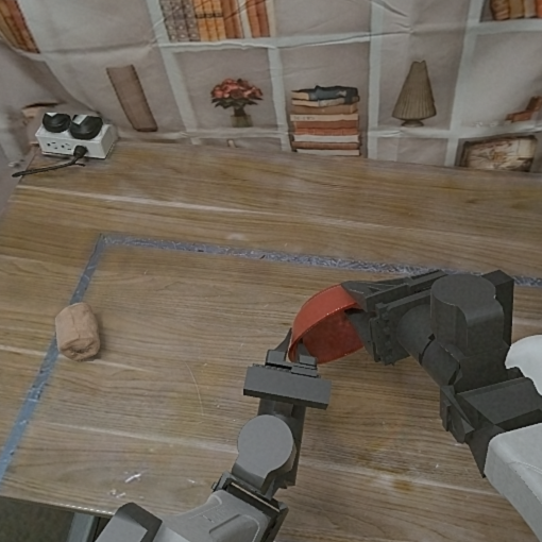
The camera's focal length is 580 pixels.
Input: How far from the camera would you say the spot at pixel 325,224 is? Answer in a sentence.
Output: Its depth is about 1075 millimetres.
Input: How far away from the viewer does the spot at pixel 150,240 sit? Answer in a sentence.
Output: I'd estimate 1066 millimetres.
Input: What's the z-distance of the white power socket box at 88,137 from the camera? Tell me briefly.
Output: 1152 millimetres.
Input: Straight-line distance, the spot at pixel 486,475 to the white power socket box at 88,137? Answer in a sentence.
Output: The distance is about 961 millimetres.
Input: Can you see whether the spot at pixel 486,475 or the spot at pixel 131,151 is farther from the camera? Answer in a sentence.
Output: The more distant is the spot at pixel 131,151.
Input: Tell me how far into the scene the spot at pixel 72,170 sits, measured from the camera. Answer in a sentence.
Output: The depth is 1180 millimetres.
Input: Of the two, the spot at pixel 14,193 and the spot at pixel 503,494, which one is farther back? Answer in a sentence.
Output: The spot at pixel 14,193 is deeper.
